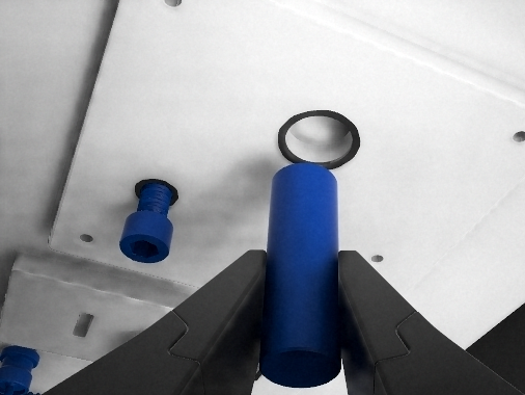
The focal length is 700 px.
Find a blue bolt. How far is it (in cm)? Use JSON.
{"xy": [143, 235], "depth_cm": 17.6}
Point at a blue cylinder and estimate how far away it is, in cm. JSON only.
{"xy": [309, 337], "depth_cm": 13.3}
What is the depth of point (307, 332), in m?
0.134
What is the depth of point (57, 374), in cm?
29.1
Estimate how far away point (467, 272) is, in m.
0.236
